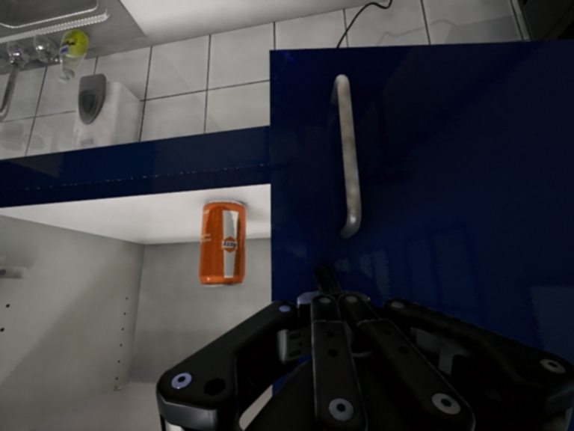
Not the pixel distance, the real one: how far is the orange can seen at 228,263 from the grey dispenser panel seen at 93,101 in cm?
Answer:
~67.0 cm
i need the depth for the tap spout seen at 12,73
Give it in cm.
Answer:
~81.8 cm
Seen from the camera, which is farther off, the grey dispenser panel seen at 93,101 or the orange can seen at 228,263?
Answer:
The grey dispenser panel
please estimate depth for the yellow dish soap bottle seen at 69,47
Give it in cm.
Answer:
~77.2 cm
